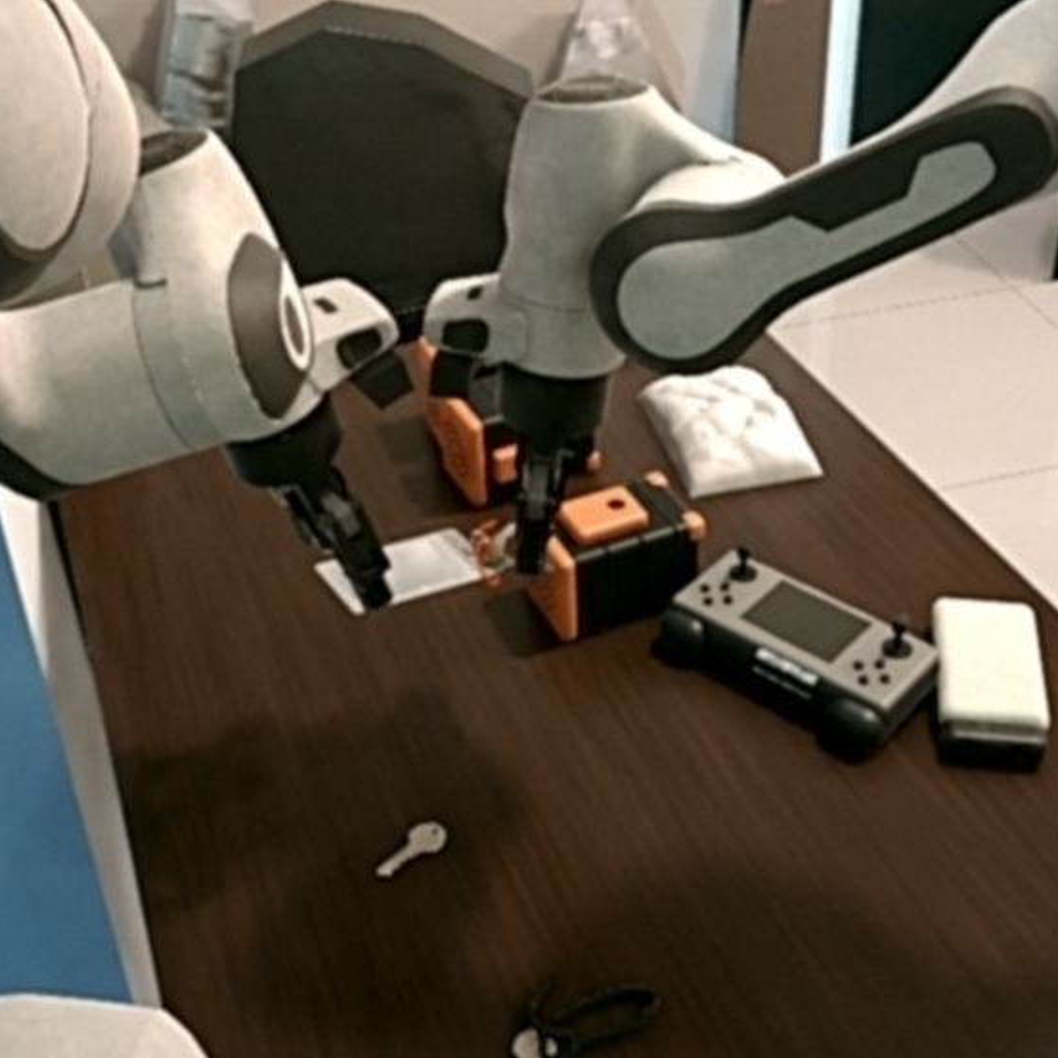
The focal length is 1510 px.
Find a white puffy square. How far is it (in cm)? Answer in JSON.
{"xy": [729, 410], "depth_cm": 139.2}
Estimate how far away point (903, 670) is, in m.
1.105
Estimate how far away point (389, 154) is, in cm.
252.7
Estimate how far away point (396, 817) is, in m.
1.062
